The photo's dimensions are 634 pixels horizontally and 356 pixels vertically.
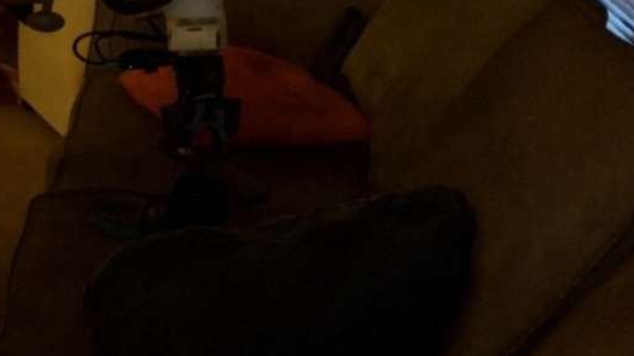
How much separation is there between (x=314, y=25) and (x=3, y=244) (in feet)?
2.710

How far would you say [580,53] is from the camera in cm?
126.1

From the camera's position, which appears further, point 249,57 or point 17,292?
point 249,57

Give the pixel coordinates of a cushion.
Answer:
(626, 163)

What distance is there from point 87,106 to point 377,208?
84.5 cm

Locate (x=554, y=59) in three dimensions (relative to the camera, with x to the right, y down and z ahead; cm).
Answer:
(31.6, -15.7, 130.6)

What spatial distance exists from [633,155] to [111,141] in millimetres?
1040

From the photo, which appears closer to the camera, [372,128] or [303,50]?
[372,128]

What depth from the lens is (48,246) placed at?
4.603 feet

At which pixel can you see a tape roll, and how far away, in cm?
(118,200), 151.1 cm

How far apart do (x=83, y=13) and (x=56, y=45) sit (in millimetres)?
181

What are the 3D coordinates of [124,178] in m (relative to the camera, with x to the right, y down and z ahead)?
(-0.327, 0.000, 1.703)

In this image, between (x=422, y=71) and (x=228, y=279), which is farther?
(x=422, y=71)

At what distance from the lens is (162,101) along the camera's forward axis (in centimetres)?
175.7

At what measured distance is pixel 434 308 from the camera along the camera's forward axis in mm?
1153

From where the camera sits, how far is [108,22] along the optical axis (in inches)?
81.04

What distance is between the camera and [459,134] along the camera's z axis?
140.5cm

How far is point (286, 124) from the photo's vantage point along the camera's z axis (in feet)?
5.752

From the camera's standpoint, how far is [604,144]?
3.590 feet
